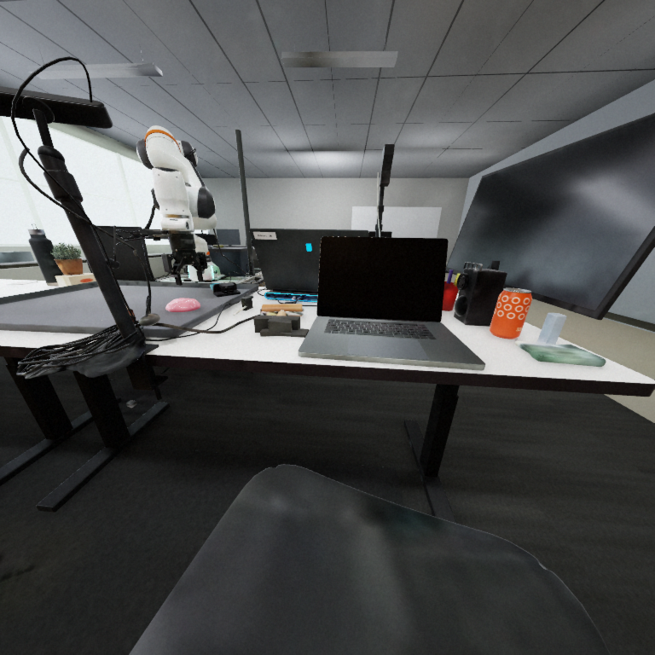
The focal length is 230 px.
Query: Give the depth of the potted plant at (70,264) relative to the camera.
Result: 1097 mm
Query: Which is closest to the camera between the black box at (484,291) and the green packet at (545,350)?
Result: The green packet
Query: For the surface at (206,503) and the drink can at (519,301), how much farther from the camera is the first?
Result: 359 mm
